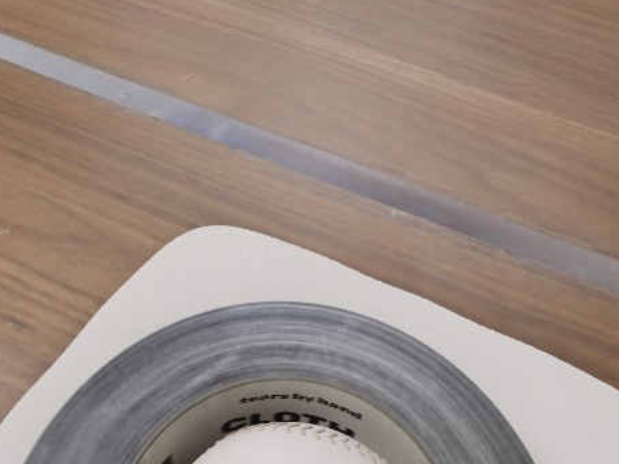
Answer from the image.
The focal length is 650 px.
In this image, the depth of the spot at pixel (232, 22) is roughly 390 mm.
The spot at pixel (117, 239) and the spot at pixel (232, 22) sit about 172 mm from each other.
The z-distance from the camera to the spot at pixel (549, 136) is 342 mm.
